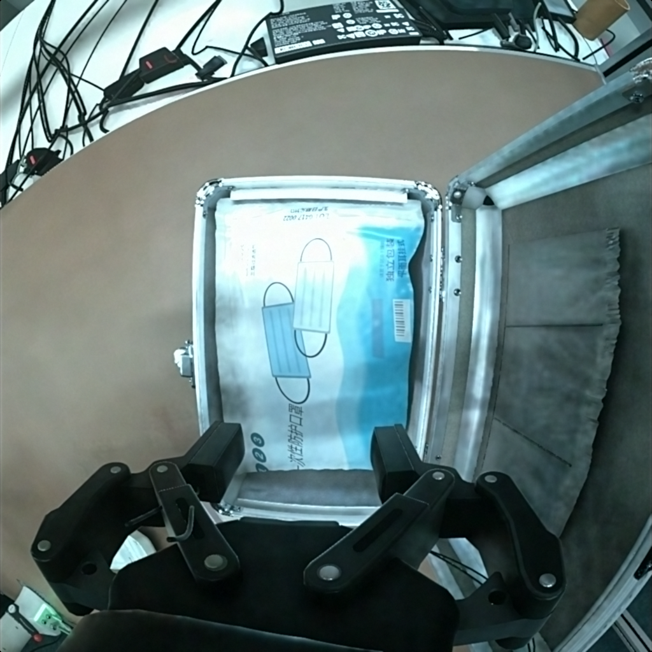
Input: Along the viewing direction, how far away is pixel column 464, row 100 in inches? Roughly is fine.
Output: About 11 inches
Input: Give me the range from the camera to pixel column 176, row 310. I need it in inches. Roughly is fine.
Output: About 13 inches
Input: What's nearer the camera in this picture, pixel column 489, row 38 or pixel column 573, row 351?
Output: Pixel column 573, row 351
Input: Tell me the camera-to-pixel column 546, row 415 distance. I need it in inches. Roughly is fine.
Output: About 5 inches
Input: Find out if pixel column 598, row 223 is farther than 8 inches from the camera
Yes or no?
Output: No
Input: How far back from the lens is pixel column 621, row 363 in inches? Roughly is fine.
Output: About 3 inches
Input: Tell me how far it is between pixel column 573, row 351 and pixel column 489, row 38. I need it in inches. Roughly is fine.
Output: About 18 inches
